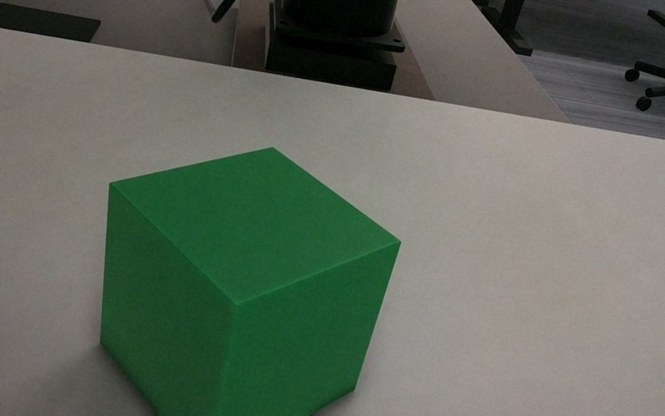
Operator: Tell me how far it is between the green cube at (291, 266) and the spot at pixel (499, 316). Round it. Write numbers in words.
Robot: four inches
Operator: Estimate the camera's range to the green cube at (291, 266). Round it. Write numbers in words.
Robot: six inches
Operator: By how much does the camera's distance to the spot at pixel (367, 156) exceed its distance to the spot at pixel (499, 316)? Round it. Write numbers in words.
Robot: three inches
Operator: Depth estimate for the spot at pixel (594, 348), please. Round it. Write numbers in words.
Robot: nine inches
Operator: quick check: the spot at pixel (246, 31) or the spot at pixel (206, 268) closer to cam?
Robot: the spot at pixel (206, 268)
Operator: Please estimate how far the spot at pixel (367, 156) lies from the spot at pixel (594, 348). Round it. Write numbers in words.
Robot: five inches
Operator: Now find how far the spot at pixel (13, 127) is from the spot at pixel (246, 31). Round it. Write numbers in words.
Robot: ten inches
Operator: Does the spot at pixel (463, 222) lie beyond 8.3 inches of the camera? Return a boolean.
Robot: true
